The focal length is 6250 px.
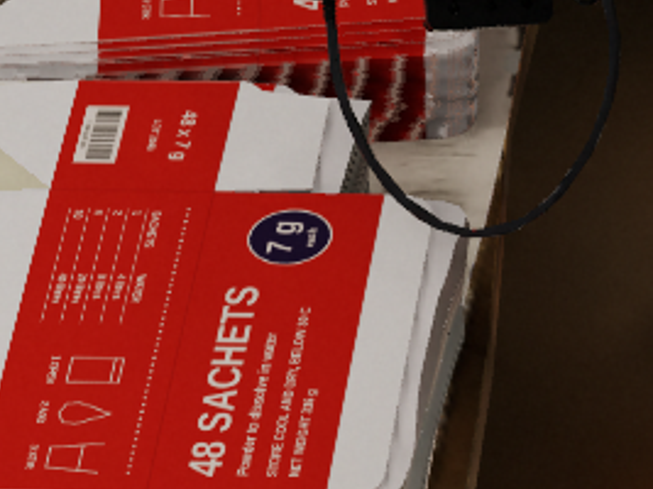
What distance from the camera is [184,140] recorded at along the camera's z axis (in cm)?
321.7

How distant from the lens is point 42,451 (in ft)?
10.001

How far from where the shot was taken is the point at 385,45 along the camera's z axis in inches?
129.32

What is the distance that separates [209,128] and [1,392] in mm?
217

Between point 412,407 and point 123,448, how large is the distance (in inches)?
5.60

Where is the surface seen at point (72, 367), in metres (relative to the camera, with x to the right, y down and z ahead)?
(-0.126, 0.061, 3.092)

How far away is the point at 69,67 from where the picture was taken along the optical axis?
10.827 feet

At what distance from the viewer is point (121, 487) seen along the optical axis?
302.3cm

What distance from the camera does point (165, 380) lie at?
10.101ft

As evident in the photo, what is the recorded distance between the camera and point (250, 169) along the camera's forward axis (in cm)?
319.4

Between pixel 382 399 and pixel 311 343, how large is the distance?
0.187ft

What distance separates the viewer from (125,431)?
3.053m

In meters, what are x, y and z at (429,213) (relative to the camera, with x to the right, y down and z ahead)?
(0.051, -0.015, 3.081)

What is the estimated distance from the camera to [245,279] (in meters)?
3.130

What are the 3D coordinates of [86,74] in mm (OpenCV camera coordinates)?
(-126, -90, 3294)
